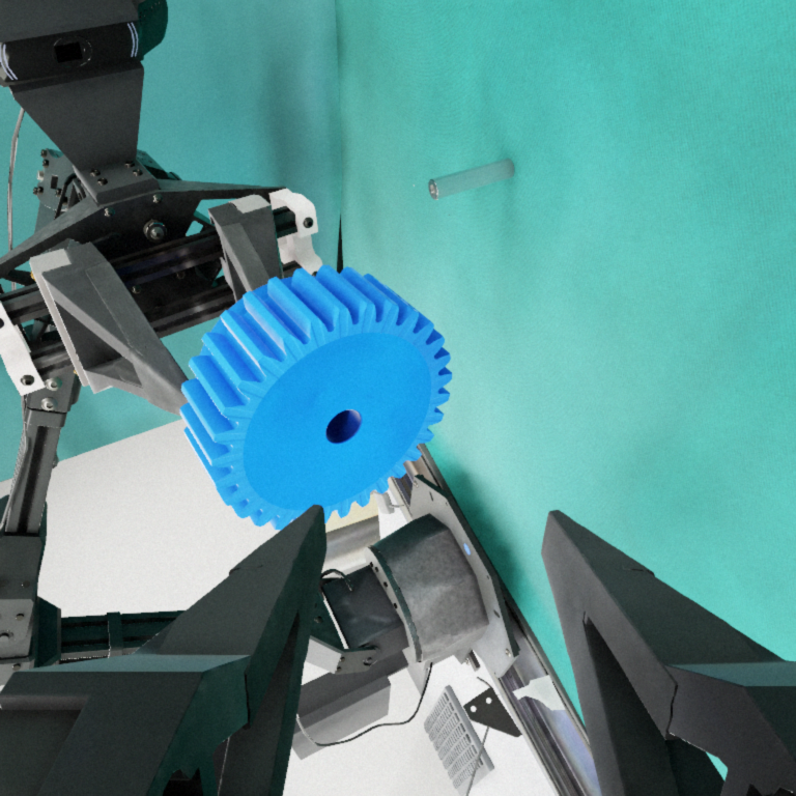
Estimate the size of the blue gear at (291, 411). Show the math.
True span ≈ 8.9 cm
Endpoints: (210, 480), (414, 308)
Apparent span = √((414 − 210)² + (480 − 308)²) = 267 px
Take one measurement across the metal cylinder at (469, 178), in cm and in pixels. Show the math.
True span ≈ 5.4 cm
Endpoints: (429, 190), (513, 166)
Apparent span = √((513 − 429)² + (190 − 166)²) = 87 px
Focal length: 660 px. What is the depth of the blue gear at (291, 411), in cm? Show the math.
Depth = focal length × true span / apparent span = 660 × 8.9 / 267 = 22.0 cm
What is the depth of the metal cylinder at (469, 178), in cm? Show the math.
Depth = focal length × true span / apparent span = 660 × 5.4 / 87 = 41.0 cm
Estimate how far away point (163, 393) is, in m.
0.250
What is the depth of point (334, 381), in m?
0.220
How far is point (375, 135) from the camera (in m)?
0.580
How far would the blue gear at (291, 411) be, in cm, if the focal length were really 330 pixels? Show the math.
Depth = focal length × true span / apparent span = 330 × 8.9 / 267 = 11.0 cm
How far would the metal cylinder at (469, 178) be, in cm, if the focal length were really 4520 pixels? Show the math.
Depth = focal length × true span / apparent span = 4520 × 5.4 / 87 = 280.6 cm
